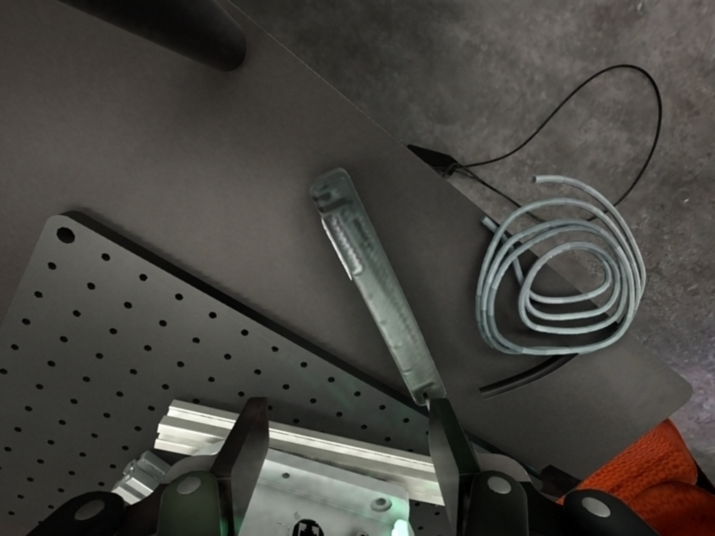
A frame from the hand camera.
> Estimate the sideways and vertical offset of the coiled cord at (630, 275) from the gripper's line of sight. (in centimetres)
To face the coiled cord at (630, 275) head-on, the hand should translate 20.2 cm to the right and 2.9 cm up.
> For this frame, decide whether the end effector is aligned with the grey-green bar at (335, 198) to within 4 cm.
nope
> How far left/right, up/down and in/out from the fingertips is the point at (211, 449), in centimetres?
The arm brings its fingertips to the point at (211, 449) by translating the gripper 9.9 cm to the left, 8.8 cm down and 9.9 cm forward.
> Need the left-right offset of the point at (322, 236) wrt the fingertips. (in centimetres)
The lateral move that lines the hand up with the point at (322, 236) is 2.1 cm to the left.
